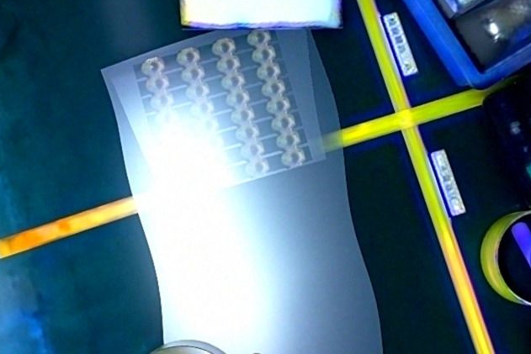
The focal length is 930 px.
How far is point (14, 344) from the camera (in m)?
0.844
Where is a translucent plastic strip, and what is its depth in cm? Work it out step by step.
Location: (254, 285)
Edge pixels: (143, 228), (345, 181)
Size in pixels = sqrt((345 - 143)**2 + (228 - 181)**2) = 207 px
Real size ~ 19.1 cm
Depth = focal length * real size / size in pixels = 930 * 19.1 / 207 = 85.8 cm
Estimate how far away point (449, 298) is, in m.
0.844
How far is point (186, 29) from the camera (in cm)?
87.0
